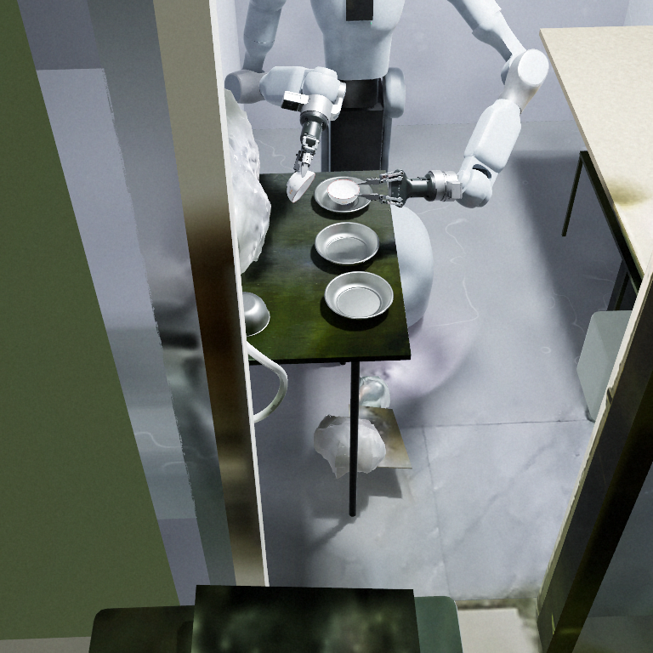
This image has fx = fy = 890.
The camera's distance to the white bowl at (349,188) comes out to 2.4 m.
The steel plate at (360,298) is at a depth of 2.2 m.
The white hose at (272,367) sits 1.8 m from the camera.
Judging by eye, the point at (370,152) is 2.7 m from the camera.
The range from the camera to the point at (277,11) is 2.3 m.
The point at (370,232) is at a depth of 2.3 m.
